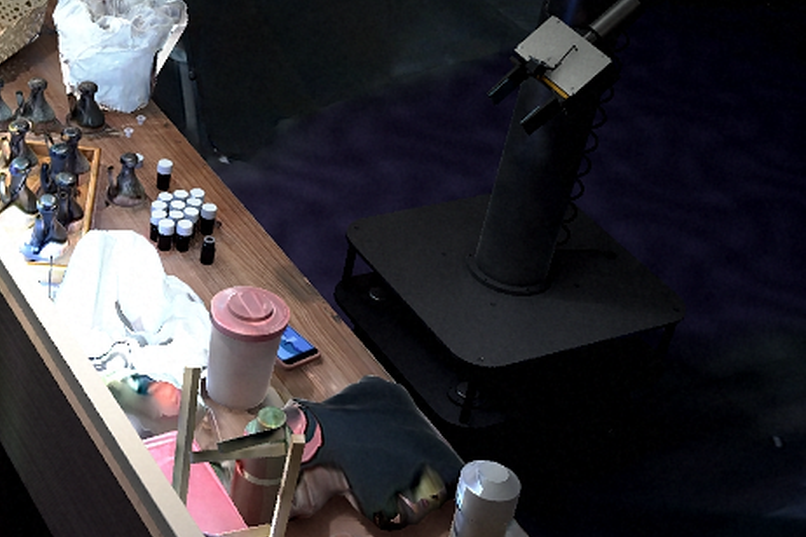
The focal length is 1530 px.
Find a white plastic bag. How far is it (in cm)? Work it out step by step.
Pixel: (124, 11)
Edges: (59, 42), (176, 42)
Size in pixels = 176 − 59 = 117 px
Real size ≈ 24.0 cm
Depth = focal length × real size / size in pixels = 1530 × 24.0 / 117 = 313.8 cm
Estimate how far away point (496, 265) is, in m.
3.201
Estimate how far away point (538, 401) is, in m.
3.188
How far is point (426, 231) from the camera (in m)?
3.362
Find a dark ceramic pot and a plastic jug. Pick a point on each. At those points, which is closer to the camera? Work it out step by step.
Dark ceramic pot: pixel (32, 110), depth ≈ 285.8 cm
Plastic jug: pixel (231, 386), depth ≈ 227.2 cm
Compare the depths: 227.2 < 285.8
Closer: plastic jug
